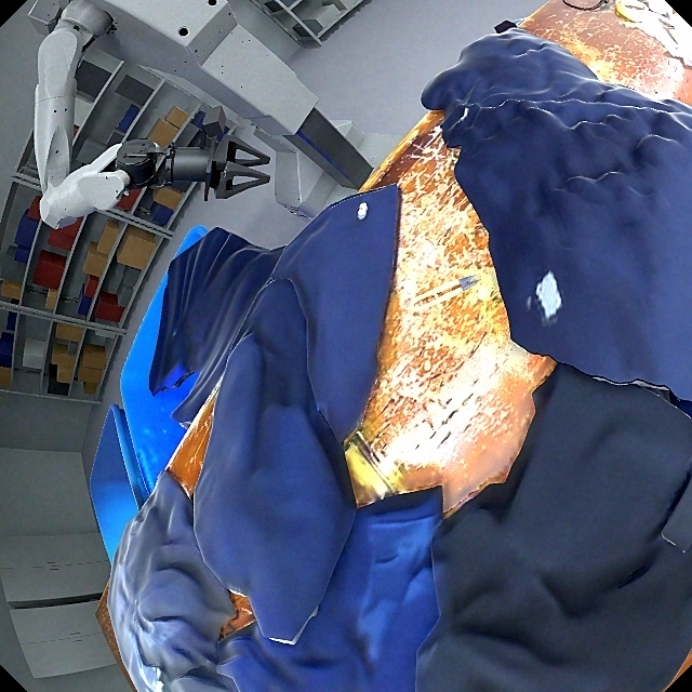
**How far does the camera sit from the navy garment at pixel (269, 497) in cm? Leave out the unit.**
42.0

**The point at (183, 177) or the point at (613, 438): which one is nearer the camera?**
point at (613, 438)

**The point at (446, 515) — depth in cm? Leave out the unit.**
37.0

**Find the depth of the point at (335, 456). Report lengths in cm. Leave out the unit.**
45.7

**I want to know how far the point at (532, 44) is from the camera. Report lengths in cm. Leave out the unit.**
33.5

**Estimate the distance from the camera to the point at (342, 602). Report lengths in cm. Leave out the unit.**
38.7

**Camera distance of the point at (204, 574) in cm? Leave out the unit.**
57.5

